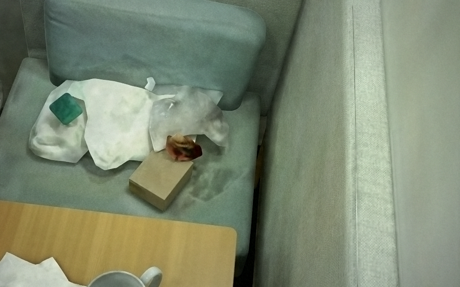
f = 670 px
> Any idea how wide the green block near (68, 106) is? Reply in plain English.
Best guess: 0.05 meters.
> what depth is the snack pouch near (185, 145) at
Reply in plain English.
The depth is 1.47 meters.
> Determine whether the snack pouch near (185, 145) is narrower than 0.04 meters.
Nope.
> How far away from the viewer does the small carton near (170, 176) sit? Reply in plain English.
Estimated at 1.48 meters.
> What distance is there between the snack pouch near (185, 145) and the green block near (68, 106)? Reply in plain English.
Just about 0.27 meters.
